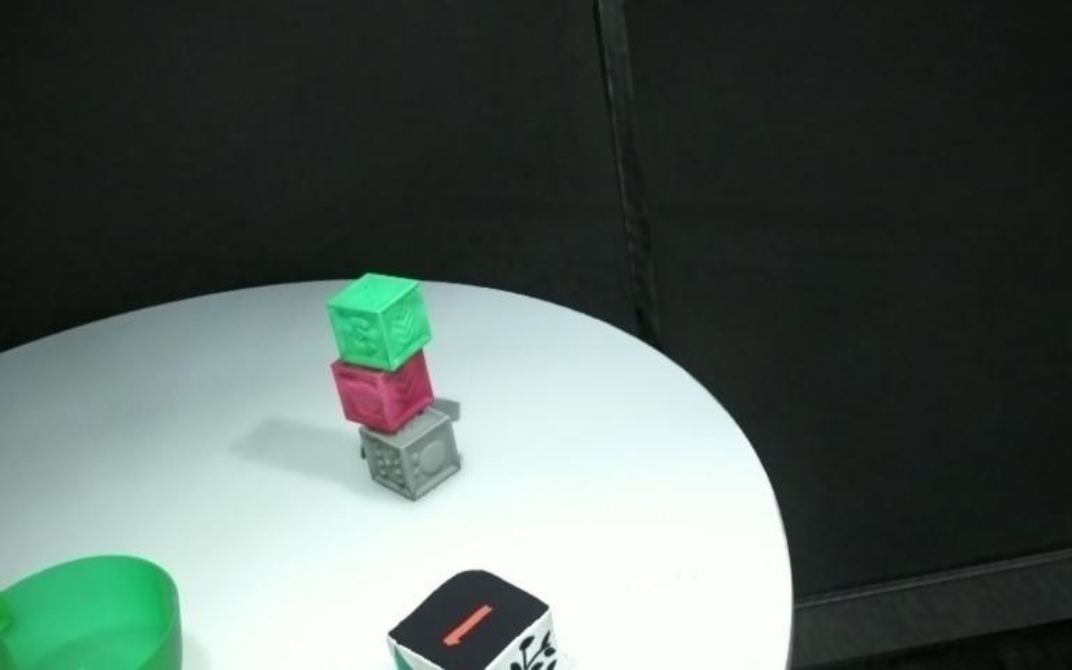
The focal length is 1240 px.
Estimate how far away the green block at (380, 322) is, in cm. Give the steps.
Real span ≈ 7.4 cm
Endpoints: (333, 333), (425, 312)
Span in pixels = sqrt((425 - 333)^2 + (333 - 312)^2) = 94 px
Distance from the camera = focal length * real span / span in pixels = 1240 * 7.4 / 94 = 97.6 cm
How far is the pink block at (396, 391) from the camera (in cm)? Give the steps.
Real span ≈ 7.4 cm
Endpoints: (340, 398), (431, 387)
Span in pixels = sqrt((431 - 340)^2 + (398 - 387)^2) = 92 px
Distance from the camera = focal length * real span / span in pixels = 1240 * 7.4 / 92 = 99.7 cm
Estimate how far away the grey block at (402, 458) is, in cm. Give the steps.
Real span ≈ 7.6 cm
Endpoints: (369, 468), (456, 443)
Span in pixels = sqrt((456 - 369)^2 + (468 - 443)^2) = 91 px
Distance from the camera = focal length * real span / span in pixels = 1240 * 7.6 / 91 = 103.6 cm
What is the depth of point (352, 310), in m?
0.954
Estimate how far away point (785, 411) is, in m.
1.678
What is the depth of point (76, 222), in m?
1.439
